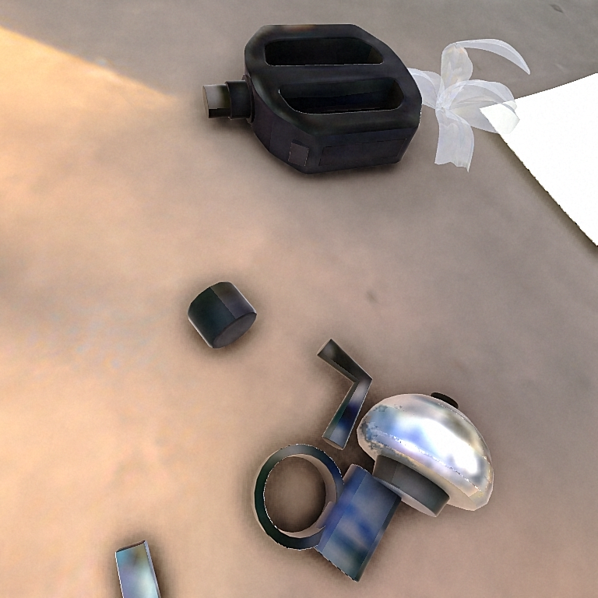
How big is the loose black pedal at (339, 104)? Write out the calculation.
Physical size ≈ 8.0 cm
Opposite edges: (244, 49), (408, 145)
Size in pixels = √((408 - 244)² + (145 - 49)²) = 190 px
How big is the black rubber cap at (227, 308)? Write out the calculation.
Physical size ≈ 1.7 cm
Opposite edges: (198, 332), (244, 296)
Size in pixels = √((244 - 198)² + (332 - 296)²) = 58 px
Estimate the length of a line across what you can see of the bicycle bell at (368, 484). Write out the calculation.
Physical size ≈ 5.5 cm
Opposite edges: (275, 541), (471, 422)
Size in pixels = √((471 - 275)² + (541 - 422)²) = 229 px
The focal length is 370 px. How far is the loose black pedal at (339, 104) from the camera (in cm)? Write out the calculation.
Distance from the camera = focal length × physical size / size in pixels = 370 × 8.0 / 190 = 15.6 cm
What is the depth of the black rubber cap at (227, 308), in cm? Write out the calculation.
Distance from the camera = focal length × physical size / size in pixels = 370 × 1.7 / 58 = 10.8 cm
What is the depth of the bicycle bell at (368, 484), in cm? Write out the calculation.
Distance from the camera = focal length × physical size / size in pixels = 370 × 5.5 / 229 = 8.9 cm
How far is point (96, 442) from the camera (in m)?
0.099
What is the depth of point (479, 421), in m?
0.124
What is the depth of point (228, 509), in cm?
9.8
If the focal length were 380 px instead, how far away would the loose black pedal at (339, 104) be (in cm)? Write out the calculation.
Distance from the camera = focal length × physical size / size in pixels = 380 × 8.0 / 190 = 16.0 cm
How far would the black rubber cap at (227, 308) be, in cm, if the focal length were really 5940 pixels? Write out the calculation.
Distance from the camera = focal length × physical size / size in pixels = 5940 × 1.7 / 58 = 174.1 cm
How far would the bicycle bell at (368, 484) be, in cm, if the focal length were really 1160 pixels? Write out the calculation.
Distance from the camera = focal length × physical size / size in pixels = 1160 × 5.5 / 229 = 27.9 cm
